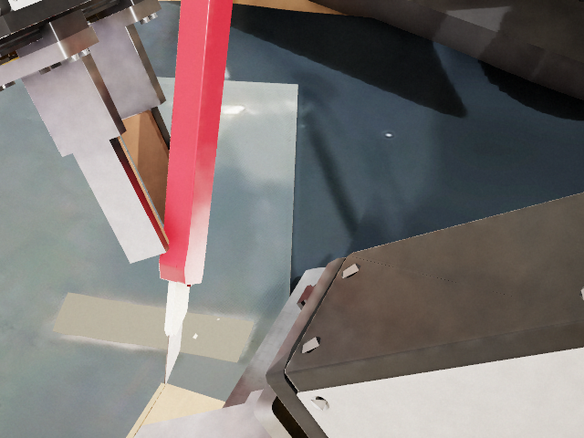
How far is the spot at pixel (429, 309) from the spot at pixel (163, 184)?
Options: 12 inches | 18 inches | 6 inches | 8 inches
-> 8 inches
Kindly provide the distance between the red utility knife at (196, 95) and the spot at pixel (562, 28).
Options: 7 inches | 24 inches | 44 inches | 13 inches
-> 13 inches
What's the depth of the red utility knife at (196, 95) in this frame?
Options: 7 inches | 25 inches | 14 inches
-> 14 inches
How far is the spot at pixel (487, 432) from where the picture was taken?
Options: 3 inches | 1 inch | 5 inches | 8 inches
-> 8 inches
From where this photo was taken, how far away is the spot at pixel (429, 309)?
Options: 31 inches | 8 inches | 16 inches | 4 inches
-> 8 inches
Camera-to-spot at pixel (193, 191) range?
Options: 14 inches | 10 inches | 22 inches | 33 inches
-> 14 inches
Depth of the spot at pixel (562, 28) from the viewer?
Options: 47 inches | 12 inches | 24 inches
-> 24 inches
